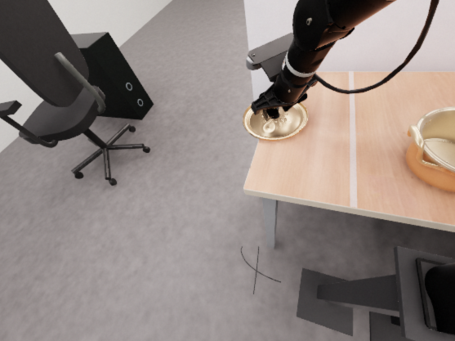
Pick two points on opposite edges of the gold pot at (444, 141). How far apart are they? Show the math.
Actual size ~ 15.8 cm
Edges: (454, 106), (454, 191)
Size in pixels = 191 - 106 = 85 px
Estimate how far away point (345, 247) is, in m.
0.972
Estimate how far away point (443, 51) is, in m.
0.446
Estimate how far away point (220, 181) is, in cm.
130.3
